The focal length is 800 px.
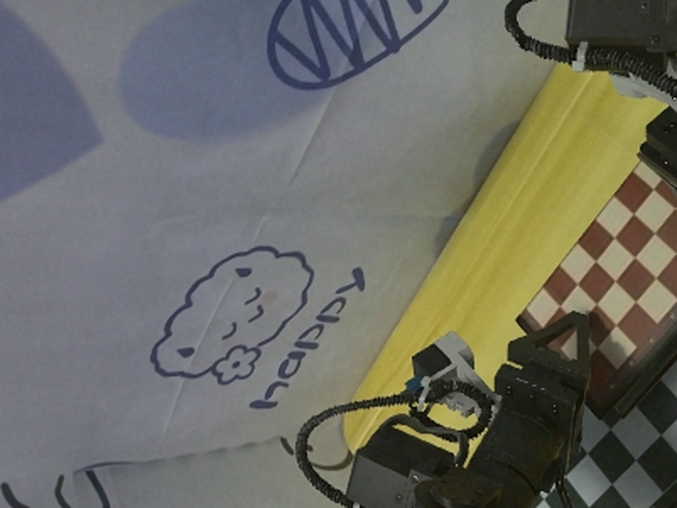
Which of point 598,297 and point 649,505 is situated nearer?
point 598,297

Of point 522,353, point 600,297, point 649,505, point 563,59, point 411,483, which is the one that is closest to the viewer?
point 563,59

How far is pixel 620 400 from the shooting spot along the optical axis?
2.190 feet

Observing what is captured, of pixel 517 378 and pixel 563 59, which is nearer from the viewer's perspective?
pixel 563 59

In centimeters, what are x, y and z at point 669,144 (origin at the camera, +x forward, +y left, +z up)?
(53.0, -22.7, 7.5)

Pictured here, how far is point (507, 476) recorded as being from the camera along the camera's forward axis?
1.896 feet

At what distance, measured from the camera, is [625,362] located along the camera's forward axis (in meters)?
0.65

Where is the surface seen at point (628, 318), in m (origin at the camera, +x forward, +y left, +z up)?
(0.647, -0.241, -0.054)

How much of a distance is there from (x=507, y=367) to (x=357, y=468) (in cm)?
13.8

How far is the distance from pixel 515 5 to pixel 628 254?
0.24 meters

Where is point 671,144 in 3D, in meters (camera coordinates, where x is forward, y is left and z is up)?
(0.530, -0.228, 0.075)

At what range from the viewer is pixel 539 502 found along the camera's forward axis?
80.5 centimetres

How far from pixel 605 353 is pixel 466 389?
129 millimetres

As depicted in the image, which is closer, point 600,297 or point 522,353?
point 522,353

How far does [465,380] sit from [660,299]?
17.3 cm

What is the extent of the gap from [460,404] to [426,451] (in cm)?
6.8

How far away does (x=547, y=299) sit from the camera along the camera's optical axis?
27.91 inches

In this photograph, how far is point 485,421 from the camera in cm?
61.5

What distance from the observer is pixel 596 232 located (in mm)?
677

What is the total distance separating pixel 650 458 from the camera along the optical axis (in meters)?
0.72

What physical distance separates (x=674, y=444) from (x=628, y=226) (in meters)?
0.21

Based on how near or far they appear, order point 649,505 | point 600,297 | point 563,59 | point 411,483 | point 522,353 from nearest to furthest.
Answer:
point 563,59, point 411,483, point 522,353, point 600,297, point 649,505

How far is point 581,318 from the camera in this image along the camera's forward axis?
25.91 inches
